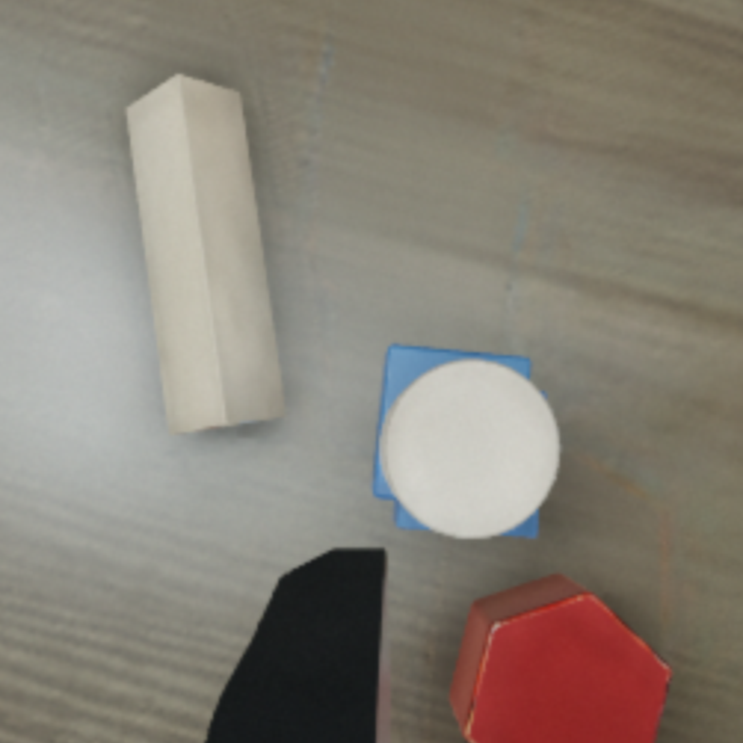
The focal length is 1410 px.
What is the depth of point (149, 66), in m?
0.325
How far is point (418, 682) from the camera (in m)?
0.309
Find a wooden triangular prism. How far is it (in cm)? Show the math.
Location: (199, 288)
Edge pixels: (177, 74), (227, 426)
Size in pixels = sqrt((227 - 177)^2 + (426 - 74)^2) = 356 px
Actual size ≈ 7.6 cm
Distance from the camera = focal length * actual size / size in pixels = 1410 * 7.6 / 356 = 30.1 cm
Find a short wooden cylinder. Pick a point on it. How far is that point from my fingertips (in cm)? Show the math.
Where the fingertips would meet: at (614, 630), depth ≈ 16.8 cm
Short wooden cylinder: at (475, 475), depth ≈ 22.9 cm
Forward = object depth - fingertip depth = 22.9 - 16.8 = 6.1 cm
Right of the fingertips ≈ -1.7 cm
Down from the fingertips ≈ -0.7 cm
Straight-line distance = sqrt(forward^2 + right^2 + down^2) = sqrt(6.1^2 + (-1.7)^2 + (-0.7)^2) = 6.4 cm
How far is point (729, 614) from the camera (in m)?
0.317
